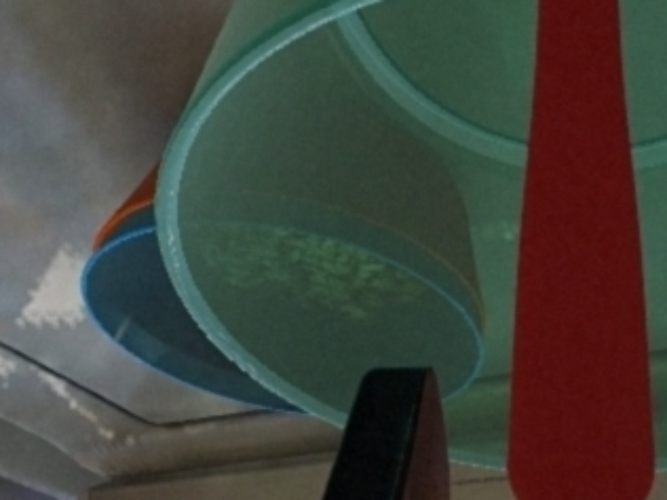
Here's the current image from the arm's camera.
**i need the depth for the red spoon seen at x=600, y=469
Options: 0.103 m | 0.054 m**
0.103 m

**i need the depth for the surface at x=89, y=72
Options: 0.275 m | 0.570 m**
0.275 m

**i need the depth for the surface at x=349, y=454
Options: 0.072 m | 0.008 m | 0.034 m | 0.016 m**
0.072 m

